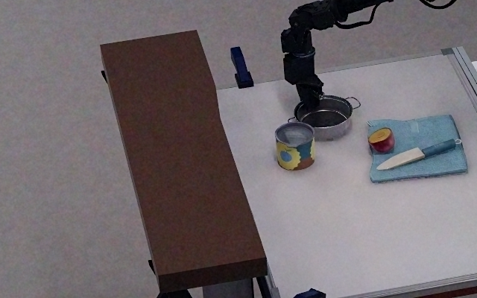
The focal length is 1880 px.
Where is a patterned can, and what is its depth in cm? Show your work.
Location: (300, 135)
Edges: (294, 121), (295, 171)
Apparent span = √((295 - 294)² + (171 - 121)²) = 50 px
Real span ≈ 8.5 cm
Depth = focal length · real span / apparent span = 1880 · 8.5 / 50 = 319.6 cm
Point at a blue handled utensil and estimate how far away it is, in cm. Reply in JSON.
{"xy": [407, 154], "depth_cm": 309.8}
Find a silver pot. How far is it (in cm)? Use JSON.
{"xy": [333, 106], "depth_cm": 323.1}
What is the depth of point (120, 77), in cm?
315.9
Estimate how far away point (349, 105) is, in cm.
319.9
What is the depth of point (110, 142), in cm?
448.1
